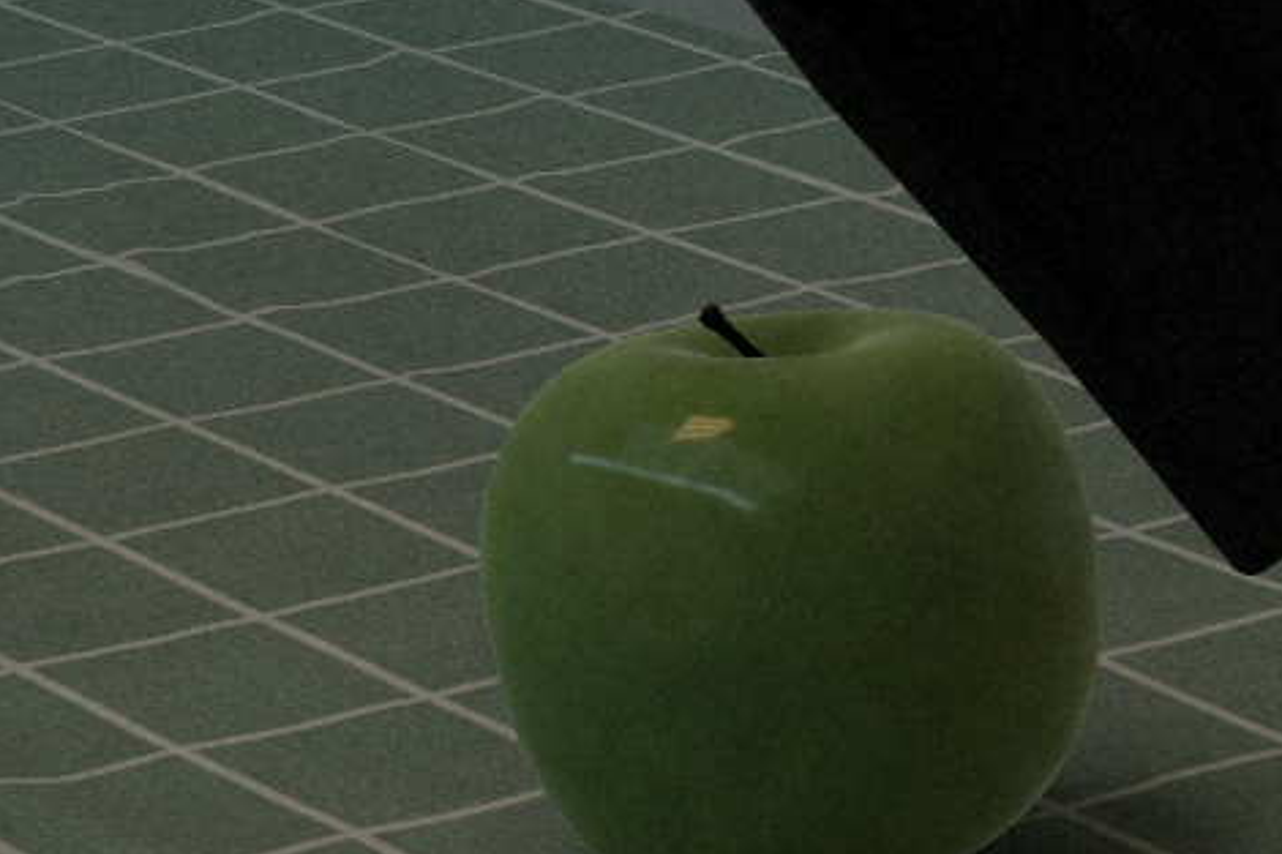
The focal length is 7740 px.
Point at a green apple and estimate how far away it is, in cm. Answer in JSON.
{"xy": [778, 587], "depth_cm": 93.2}
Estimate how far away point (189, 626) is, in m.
1.094
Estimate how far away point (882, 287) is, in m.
1.255
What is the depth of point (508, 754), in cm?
103.3
